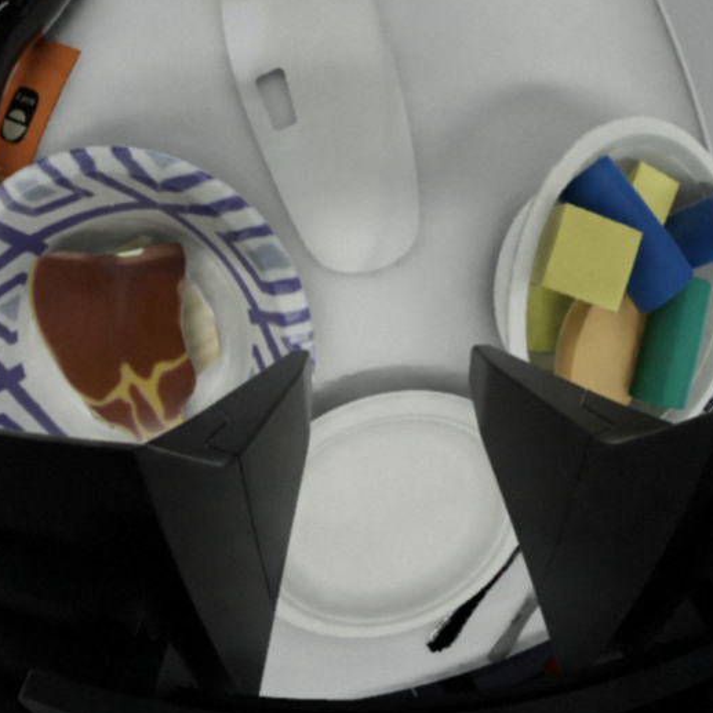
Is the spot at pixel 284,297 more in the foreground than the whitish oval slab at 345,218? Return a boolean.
true
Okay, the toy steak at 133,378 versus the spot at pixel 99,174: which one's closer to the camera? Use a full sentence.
When the toy steak at 133,378 and the spot at pixel 99,174 are compared by distance to the camera, the closer is the spot at pixel 99,174.
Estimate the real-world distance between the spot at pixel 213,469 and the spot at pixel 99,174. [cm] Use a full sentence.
As the crow flies, the spot at pixel 213,469 to the spot at pixel 99,174 is 12.9 centimetres.
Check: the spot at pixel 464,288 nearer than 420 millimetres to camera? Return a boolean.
true
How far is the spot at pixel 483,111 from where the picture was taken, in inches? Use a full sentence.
From where the picture was taken, the spot at pixel 483,111 is about 7.6 inches away.
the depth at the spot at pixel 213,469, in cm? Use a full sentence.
In this image, the depth of the spot at pixel 213,469 is roughly 5.1 centimetres.
